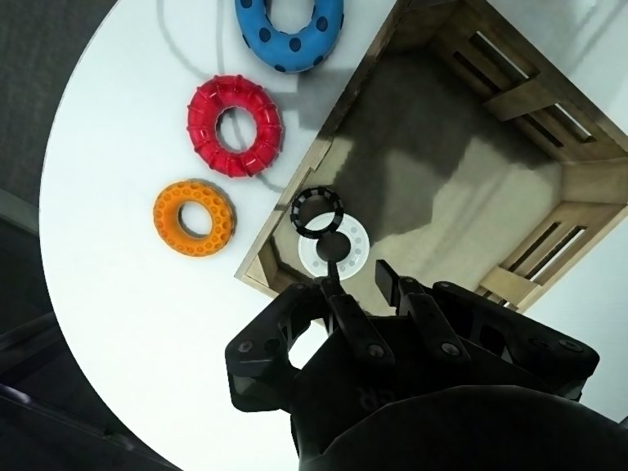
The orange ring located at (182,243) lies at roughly 222 millimeters from the camera.
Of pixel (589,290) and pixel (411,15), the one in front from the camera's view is pixel (411,15).
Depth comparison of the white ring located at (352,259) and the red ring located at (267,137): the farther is the white ring.
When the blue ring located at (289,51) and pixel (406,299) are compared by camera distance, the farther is the blue ring located at (289,51).
